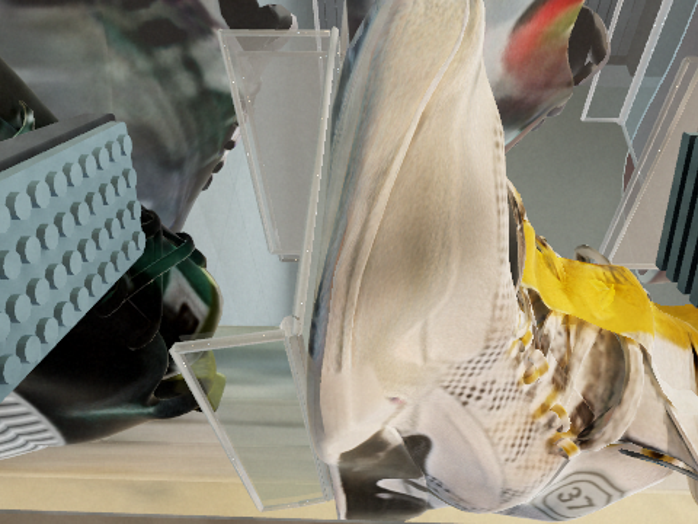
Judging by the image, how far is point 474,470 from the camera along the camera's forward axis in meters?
0.179

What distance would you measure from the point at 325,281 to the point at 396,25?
4.9cm

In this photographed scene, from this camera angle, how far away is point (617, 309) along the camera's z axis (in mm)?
183

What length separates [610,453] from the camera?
0.192m

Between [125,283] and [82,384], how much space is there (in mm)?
41

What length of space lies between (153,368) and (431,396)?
0.401 ft

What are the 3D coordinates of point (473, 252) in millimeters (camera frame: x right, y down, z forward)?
(25, -2, 122)

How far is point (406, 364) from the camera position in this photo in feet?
0.441

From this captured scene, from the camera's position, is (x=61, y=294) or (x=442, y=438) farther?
(x=442, y=438)

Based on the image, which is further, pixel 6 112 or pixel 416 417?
pixel 6 112

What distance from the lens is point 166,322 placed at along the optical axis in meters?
0.237

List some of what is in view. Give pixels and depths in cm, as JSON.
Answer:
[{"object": "white shoe", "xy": [484, 310], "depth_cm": 13.3}]

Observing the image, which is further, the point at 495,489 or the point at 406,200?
the point at 495,489

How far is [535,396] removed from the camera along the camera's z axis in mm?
166

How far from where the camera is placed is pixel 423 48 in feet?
0.355

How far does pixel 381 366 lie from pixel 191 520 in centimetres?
11.1

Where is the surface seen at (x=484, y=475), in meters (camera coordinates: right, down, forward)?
(0.040, 0.062, 0.179)

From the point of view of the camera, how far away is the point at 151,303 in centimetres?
23.2
